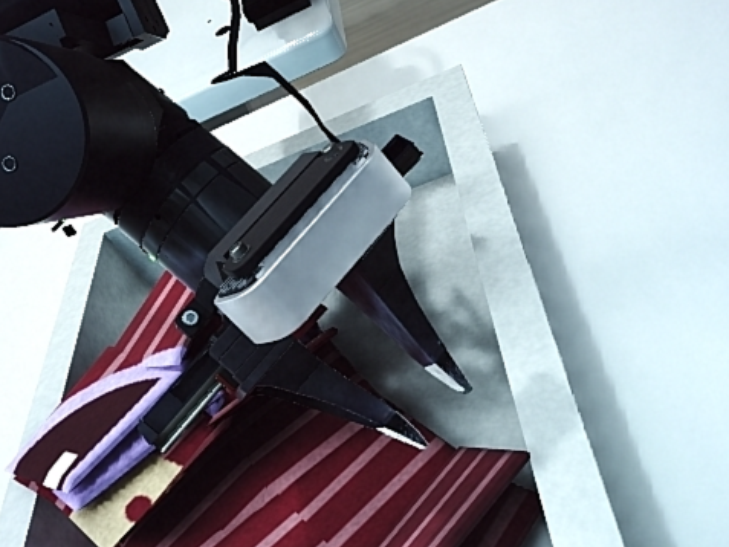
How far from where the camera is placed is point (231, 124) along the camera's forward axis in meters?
0.709

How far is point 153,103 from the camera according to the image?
31.6cm

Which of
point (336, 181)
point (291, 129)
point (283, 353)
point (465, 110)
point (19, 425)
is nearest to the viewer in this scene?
point (336, 181)

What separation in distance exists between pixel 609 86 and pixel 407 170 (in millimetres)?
236

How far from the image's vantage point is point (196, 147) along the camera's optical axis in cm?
31.9

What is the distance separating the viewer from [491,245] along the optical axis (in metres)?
0.378

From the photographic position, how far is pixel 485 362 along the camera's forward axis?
1.345 ft

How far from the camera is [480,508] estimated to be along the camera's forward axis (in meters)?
0.285

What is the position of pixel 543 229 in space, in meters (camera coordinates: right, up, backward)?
(0.103, 0.025, -0.464)

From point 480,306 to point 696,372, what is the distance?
11.6 cm

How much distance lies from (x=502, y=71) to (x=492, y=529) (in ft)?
1.208

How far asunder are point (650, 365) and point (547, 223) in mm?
118

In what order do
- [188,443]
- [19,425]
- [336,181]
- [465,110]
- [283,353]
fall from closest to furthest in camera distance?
[336,181] < [283,353] < [188,443] < [465,110] < [19,425]

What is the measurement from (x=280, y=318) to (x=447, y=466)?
144mm

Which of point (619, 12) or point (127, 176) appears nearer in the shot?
point (127, 176)

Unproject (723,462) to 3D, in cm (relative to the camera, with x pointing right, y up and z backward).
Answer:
(14.8, -7.8, -33.3)

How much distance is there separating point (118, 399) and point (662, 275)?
0.919ft

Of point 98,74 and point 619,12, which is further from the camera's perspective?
point 619,12

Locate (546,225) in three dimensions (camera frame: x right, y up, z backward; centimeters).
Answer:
(10.5, 2.8, -46.6)

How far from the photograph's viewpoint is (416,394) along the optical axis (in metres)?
0.414

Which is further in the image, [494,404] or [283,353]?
[494,404]

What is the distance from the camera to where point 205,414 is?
38.5 cm

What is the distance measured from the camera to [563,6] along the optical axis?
2.023ft
